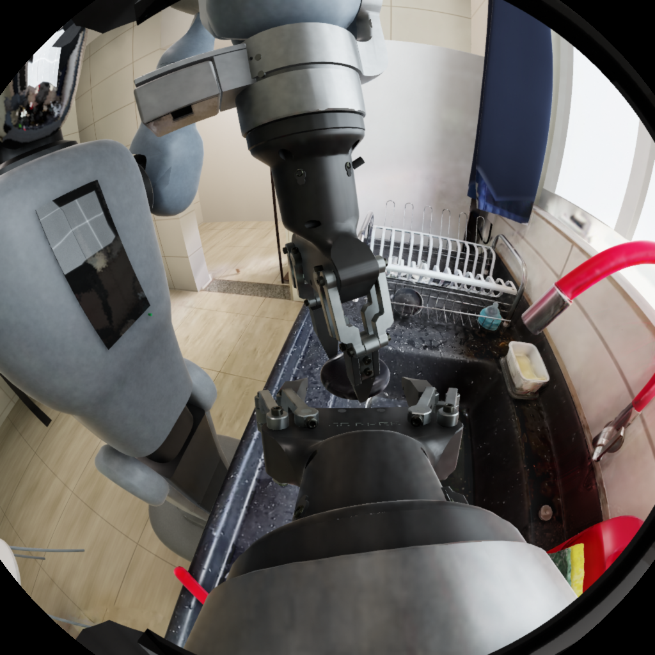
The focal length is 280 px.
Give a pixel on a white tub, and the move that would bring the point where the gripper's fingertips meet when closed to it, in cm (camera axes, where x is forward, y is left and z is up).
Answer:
(518, 357), offset (28.2, -40.3, -2.3)

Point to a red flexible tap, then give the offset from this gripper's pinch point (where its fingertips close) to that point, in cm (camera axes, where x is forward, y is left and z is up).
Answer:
(579, 281), offset (-7.6, -18.2, 8.2)

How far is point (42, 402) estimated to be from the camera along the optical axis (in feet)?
0.525

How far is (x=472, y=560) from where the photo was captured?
2.2 centimetres

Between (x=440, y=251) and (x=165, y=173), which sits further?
(x=440, y=251)

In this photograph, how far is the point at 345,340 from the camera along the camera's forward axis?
0.509ft

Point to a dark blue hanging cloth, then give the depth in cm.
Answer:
(511,86), 38.0 cm

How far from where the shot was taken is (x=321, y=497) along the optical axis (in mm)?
60

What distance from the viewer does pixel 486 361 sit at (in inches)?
21.45

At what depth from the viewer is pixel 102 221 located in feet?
0.584

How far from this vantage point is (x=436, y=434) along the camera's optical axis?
0.344ft

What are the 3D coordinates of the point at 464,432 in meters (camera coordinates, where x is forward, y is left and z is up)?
(0.521, -0.298, -0.229)

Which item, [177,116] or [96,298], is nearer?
[177,116]

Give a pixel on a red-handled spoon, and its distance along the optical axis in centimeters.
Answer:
[202,595], 19.6 centimeters

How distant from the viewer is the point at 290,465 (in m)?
0.101

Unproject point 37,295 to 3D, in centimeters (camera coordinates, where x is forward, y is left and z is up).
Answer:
(12.9, 22.6, 2.5)

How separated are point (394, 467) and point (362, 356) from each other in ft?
0.368

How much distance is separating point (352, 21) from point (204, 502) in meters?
0.870

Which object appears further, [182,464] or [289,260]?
[182,464]

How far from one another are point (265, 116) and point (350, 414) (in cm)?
15.4

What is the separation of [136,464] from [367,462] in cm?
42.9
